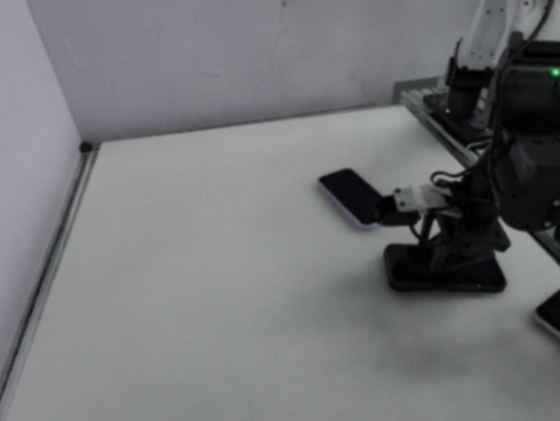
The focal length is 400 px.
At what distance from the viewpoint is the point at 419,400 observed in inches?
16.90

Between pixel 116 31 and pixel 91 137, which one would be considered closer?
pixel 116 31

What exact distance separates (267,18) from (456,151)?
0.47 meters

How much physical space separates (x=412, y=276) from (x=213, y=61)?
23.99 inches

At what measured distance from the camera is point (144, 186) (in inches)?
29.45

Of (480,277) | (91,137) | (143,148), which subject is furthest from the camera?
(91,137)

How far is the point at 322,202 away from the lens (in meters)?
0.69

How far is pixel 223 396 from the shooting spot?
443 millimetres

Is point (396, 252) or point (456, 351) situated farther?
point (396, 252)

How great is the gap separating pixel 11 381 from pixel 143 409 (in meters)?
0.18

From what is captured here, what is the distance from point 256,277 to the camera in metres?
0.57

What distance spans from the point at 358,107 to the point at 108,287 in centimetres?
71.7

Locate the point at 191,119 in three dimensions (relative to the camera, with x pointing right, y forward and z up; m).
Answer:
(-0.206, 0.930, 0.211)

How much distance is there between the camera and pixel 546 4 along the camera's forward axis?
0.38 metres

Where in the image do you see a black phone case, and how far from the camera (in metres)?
[491, 288], 0.519 metres

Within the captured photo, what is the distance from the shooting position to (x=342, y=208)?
657mm

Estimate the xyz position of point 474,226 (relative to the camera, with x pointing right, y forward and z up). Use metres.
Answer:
(0.223, 0.459, -0.018)

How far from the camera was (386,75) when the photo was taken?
96.3cm
